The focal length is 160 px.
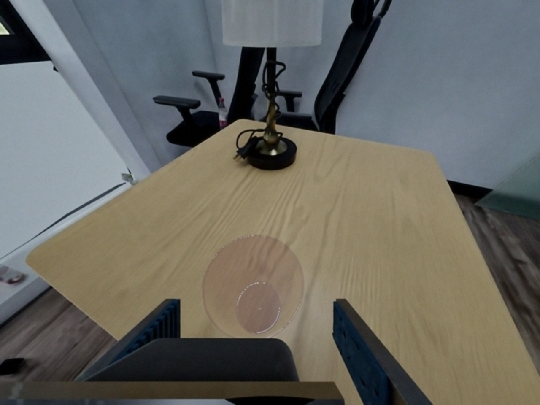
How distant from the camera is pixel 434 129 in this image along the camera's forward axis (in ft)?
3.92

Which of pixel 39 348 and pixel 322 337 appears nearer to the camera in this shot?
pixel 322 337

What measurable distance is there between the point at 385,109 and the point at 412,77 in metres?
0.21

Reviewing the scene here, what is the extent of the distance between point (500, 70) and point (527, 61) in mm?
88

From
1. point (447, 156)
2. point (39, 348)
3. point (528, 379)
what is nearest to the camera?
point (528, 379)

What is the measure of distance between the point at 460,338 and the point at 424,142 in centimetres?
159.8

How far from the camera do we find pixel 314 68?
1238 mm

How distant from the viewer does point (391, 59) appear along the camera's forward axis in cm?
105.6

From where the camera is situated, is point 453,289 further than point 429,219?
No

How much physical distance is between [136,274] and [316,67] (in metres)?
1.59

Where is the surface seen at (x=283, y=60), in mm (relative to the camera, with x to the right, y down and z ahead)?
(107, -1112, 1282)

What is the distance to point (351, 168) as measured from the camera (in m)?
0.39

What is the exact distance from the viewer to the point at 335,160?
1.364ft

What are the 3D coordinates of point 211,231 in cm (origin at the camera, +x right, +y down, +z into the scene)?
(-9.4, 4.7, 26.4)

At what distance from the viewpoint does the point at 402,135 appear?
1.29 m

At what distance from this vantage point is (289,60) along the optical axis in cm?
127.1

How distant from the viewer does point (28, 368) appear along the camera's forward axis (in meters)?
0.67
